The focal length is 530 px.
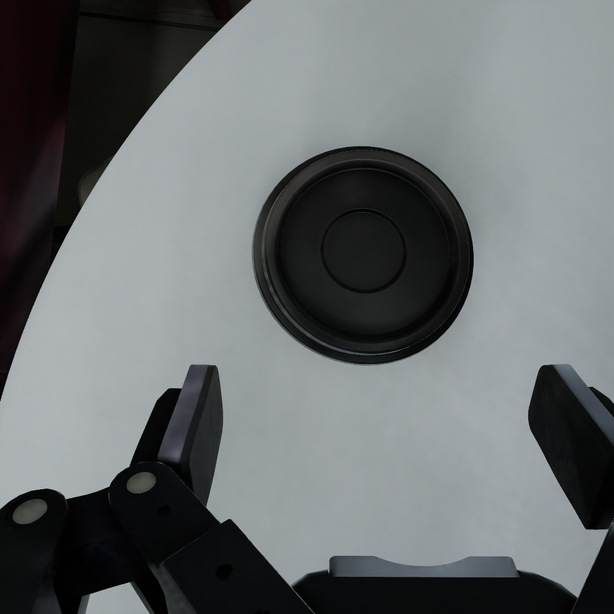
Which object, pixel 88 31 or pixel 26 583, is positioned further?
pixel 88 31

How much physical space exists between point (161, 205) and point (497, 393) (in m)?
0.21

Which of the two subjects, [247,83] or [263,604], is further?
[247,83]

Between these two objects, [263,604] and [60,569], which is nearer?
[263,604]

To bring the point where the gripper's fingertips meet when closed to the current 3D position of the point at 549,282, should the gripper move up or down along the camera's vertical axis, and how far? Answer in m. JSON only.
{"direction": "up", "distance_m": 0.030}

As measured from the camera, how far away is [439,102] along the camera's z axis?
28.6cm

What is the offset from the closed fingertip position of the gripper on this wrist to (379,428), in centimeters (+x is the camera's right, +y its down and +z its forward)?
(2.0, 5.0, 13.2)

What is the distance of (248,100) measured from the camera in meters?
0.29

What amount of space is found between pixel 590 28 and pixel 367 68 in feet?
0.40

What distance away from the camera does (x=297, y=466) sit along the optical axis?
290 mm

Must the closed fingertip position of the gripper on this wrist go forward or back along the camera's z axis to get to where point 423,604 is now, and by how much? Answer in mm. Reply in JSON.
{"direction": "back", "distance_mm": 77}

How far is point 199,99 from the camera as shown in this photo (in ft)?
0.95

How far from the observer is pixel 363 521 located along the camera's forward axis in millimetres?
289

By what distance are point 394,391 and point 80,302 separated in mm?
179

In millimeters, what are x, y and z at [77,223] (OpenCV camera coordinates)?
(-126, -46, 292)

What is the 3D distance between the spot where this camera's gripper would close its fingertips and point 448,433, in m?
0.15

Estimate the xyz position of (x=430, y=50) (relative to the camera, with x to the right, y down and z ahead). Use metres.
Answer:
(0.067, -0.139, 0.286)

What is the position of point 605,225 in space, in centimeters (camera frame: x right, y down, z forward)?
(16.0, -4.4, 28.4)

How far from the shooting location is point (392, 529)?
28.8cm

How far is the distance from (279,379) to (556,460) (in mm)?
176

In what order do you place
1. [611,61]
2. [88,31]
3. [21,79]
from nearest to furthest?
[611,61]
[21,79]
[88,31]

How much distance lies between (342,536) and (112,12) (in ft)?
3.61

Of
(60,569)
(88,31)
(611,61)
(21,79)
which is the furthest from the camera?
(88,31)

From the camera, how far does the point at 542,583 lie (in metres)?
0.08

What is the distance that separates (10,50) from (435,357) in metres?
0.36

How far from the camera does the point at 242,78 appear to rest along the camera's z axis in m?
0.29

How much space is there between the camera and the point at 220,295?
0.29 metres
